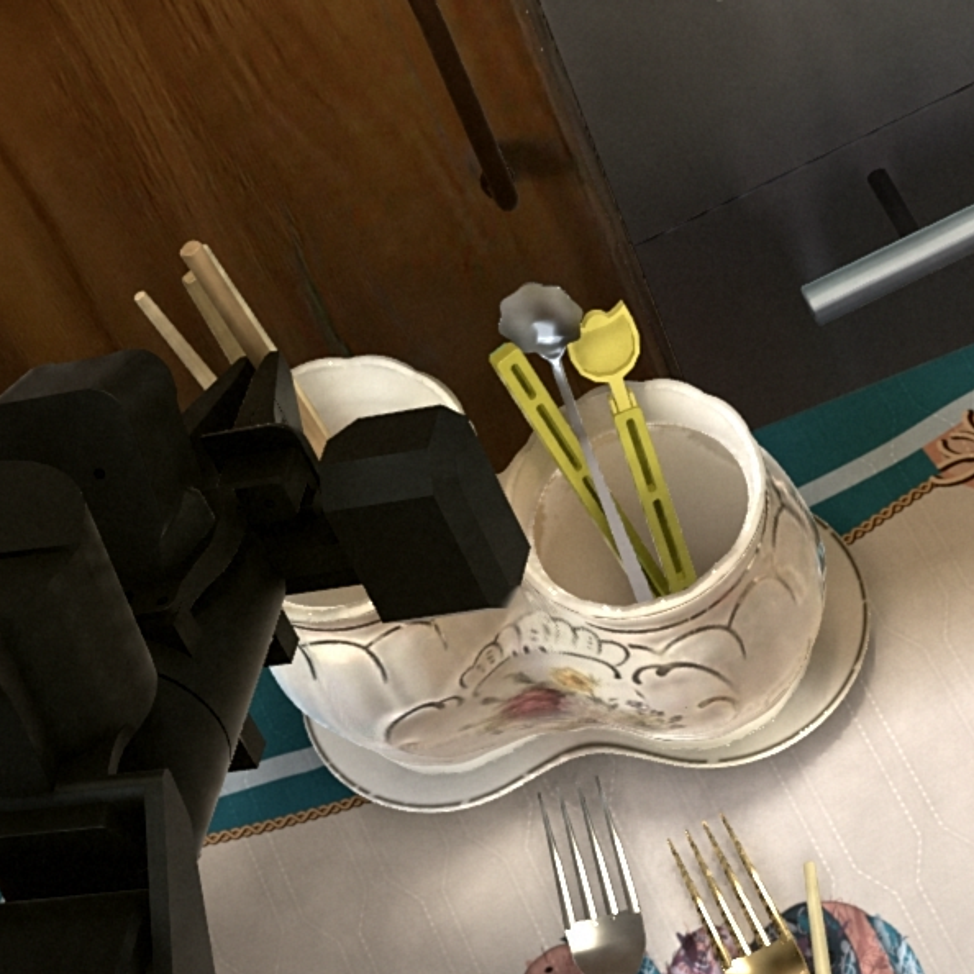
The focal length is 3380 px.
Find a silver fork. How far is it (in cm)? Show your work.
Location: (618, 933)
Endpoints: (564, 926), (639, 906)
Size in the image = √((639 − 564)² + (926 − 906)²) = 78 px
Real size ≈ 2.6 cm
Distance = focal length × real size / size in the image = 3380 × 2.6 / 78 = 112.7 cm
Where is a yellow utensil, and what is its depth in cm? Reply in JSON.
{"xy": [553, 423], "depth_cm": 107.9}
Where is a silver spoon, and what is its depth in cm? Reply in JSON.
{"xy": [528, 314], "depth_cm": 106.2}
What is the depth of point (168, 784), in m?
0.842
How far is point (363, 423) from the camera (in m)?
0.936
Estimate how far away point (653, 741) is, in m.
1.142
